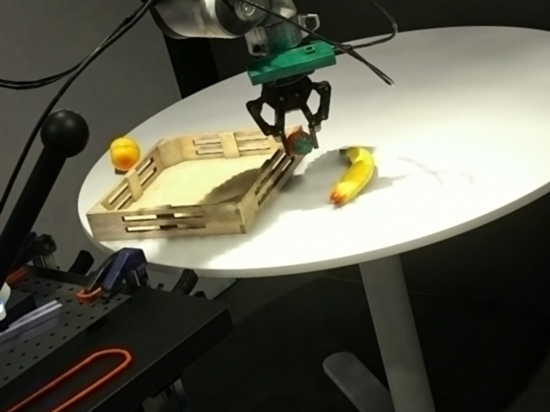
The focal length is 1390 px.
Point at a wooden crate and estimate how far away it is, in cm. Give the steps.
Pixel: (235, 186)
Endpoints: (110, 188), (287, 179)
Size in pixels = sqrt((287 - 110)^2 + (188 - 179)^2) = 177 px
Physical size: about 30.5 cm
Depth = focal length * physical size / size in pixels = 1390 * 30.5 / 177 = 239.5 cm
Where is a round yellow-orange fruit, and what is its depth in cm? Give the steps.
Pixel: (128, 152)
Endpoints: (112, 164), (135, 141)
Size in pixels = sqrt((135 - 112)^2 + (164 - 141)^2) = 33 px
Physical size: about 5.8 cm
Depth = focal length * physical size / size in pixels = 1390 * 5.8 / 33 = 244.3 cm
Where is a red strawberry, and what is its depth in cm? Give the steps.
Pixel: (295, 145)
Endpoints: (288, 143), (313, 143)
Size in pixels = 313 - 288 = 25 px
Physical size: about 4.2 cm
Depth = focal length * physical size / size in pixels = 1390 * 4.2 / 25 = 233.5 cm
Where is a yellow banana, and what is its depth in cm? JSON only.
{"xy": [355, 172], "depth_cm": 224.0}
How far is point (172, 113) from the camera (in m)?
2.813
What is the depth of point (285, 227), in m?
2.195
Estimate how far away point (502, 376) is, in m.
3.039
